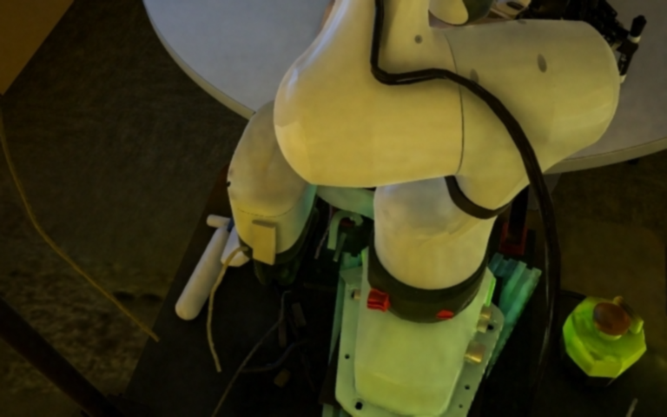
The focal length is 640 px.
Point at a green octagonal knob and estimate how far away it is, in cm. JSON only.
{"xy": [597, 326], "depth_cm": 68.7}
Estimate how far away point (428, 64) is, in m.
0.432
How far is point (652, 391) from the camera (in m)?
0.725
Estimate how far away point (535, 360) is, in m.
0.755
